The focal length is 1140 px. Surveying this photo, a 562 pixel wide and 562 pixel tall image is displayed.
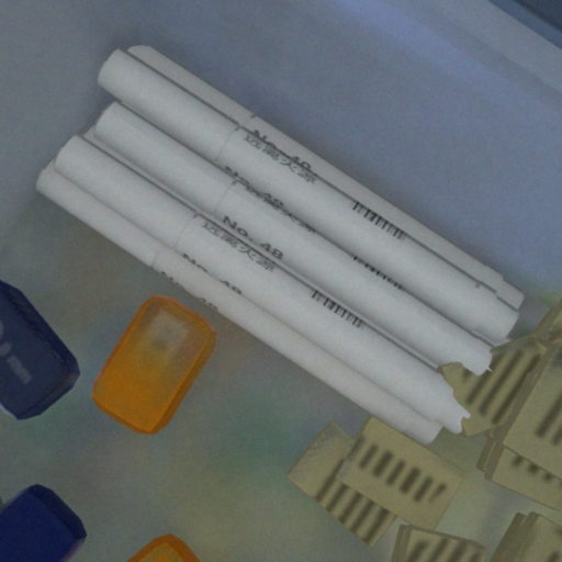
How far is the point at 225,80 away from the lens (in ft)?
1.099

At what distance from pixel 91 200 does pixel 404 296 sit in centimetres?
9.5

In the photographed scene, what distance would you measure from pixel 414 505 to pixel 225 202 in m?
0.101

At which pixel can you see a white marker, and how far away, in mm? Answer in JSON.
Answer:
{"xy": [350, 284], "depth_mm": 320}

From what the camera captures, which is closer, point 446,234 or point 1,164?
point 1,164

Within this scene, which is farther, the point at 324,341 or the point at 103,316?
the point at 103,316

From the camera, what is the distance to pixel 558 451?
0.301 meters

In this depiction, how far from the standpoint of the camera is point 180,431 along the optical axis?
339 millimetres

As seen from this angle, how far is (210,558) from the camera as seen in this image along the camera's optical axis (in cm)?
33.5

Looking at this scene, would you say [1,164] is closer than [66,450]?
Yes

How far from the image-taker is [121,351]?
1.058ft

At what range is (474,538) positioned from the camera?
33.7 cm

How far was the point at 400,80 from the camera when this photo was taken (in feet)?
0.883

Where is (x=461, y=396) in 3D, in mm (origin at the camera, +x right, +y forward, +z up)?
(50, 318, -32)

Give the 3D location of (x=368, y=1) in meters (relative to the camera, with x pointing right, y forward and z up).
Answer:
(0.019, 0.250, 0.061)

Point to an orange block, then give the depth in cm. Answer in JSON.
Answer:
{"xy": [178, 339], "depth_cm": 32.2}

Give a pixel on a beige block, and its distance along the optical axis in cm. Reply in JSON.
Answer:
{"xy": [312, 476], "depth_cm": 32.8}

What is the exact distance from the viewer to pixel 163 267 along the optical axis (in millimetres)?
334

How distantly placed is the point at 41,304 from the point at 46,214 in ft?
0.089

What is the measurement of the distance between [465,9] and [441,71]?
0.053ft
